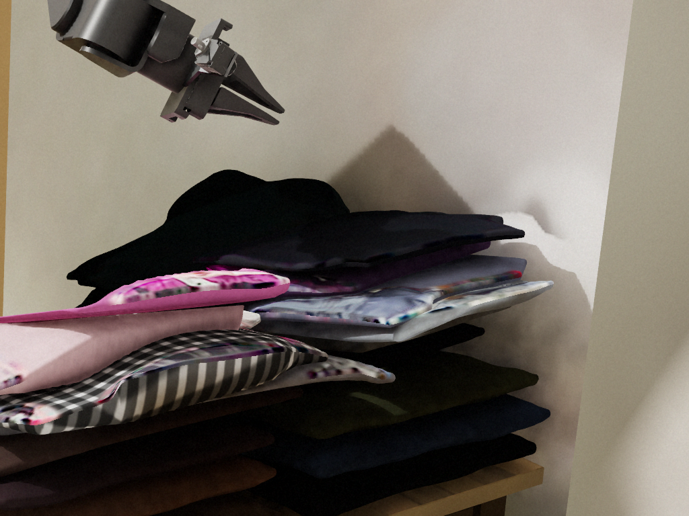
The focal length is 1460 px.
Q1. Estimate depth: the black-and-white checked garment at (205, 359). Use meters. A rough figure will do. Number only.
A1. 1.2

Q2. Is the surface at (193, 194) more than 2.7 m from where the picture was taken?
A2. Nope

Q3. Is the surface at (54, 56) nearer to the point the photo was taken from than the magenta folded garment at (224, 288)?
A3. Nope

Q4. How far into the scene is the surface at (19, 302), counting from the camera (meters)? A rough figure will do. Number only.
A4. 2.5

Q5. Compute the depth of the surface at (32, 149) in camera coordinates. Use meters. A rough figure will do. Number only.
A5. 2.4

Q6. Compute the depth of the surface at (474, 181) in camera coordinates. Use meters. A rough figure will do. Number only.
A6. 1.7

